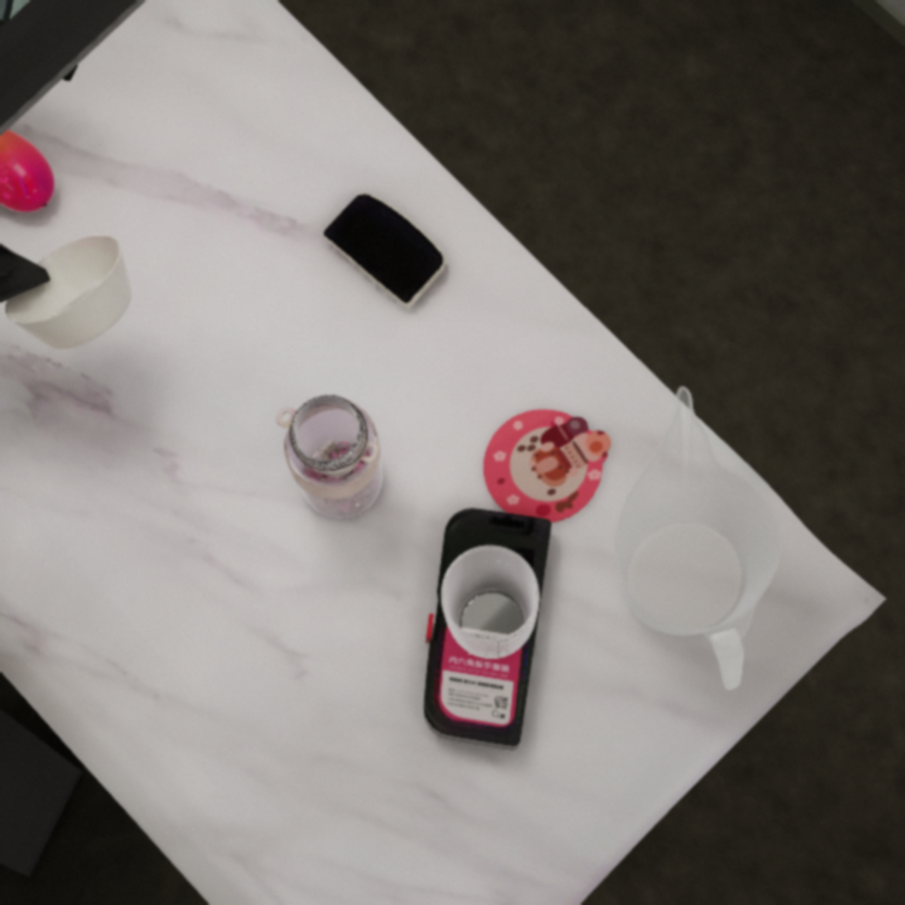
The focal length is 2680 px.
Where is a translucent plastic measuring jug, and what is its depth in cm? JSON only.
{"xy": [666, 567], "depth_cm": 256.2}
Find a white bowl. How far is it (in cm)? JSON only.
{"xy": [89, 297], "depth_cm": 239.4}
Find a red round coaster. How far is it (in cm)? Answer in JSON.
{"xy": [549, 478], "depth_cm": 258.3}
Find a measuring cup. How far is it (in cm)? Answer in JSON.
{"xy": [477, 581], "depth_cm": 249.5}
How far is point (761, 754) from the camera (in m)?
3.23
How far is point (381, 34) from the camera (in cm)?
346.3
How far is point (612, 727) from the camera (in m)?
2.53
